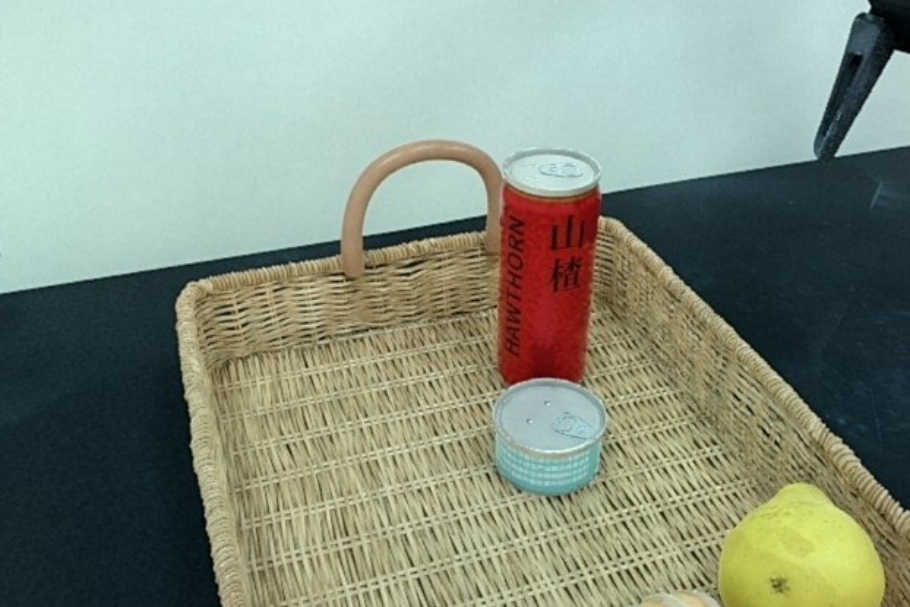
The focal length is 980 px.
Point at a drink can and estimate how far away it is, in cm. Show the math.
Location: (544, 280)
Edges: (499, 265), (593, 269)
Size in pixels = sqrt((593 - 499)**2 + (269 - 265)**2) = 94 px
Real size ~ 5.3 cm
Depth = focal length * real size / size in pixels = 980 * 5.3 / 94 = 55.3 cm
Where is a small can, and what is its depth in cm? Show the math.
Location: (553, 439)
Edges: (495, 437), (602, 437)
Size in pixels = 602 - 495 = 107 px
Real size ~ 5.6 cm
Depth = focal length * real size / size in pixels = 980 * 5.6 / 107 = 51.3 cm
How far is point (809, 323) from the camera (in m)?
0.681
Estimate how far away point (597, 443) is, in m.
0.518
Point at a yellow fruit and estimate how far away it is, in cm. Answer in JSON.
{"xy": [798, 593], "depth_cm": 40.4}
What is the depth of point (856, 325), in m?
0.682
